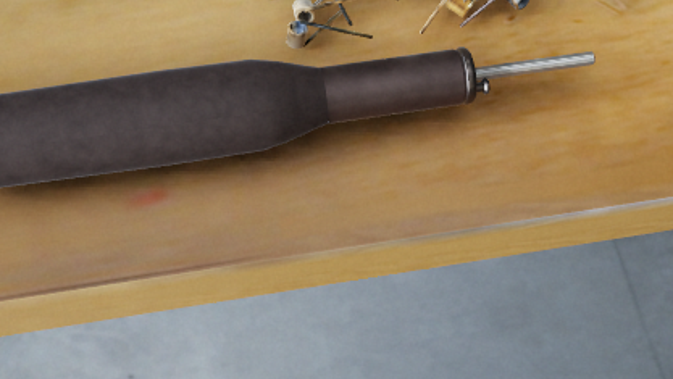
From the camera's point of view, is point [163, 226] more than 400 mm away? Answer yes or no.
no
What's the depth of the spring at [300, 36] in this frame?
around 210 mm
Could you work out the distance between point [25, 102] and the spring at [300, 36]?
around 58 mm
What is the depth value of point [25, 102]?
around 184 mm
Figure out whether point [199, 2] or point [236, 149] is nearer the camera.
point [236, 149]
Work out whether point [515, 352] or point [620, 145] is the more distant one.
point [515, 352]
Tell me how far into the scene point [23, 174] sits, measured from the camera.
around 185 mm
